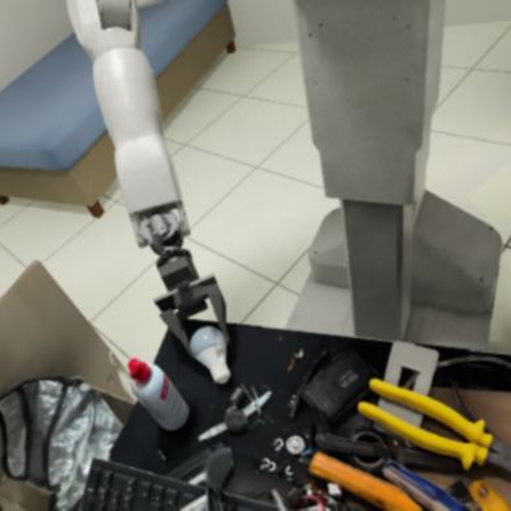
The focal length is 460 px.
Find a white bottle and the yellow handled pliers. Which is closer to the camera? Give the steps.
White bottle: pixel (148, 394), depth ≈ 57.5 cm
Yellow handled pliers: pixel (479, 454), depth ≈ 49.5 cm
Comparison: 49.5 < 57.5
Closer to the camera: yellow handled pliers
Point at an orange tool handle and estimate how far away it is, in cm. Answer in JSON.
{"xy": [333, 471], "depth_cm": 52.7}
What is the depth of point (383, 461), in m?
0.530
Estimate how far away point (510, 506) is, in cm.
46.2
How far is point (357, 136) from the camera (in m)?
0.772
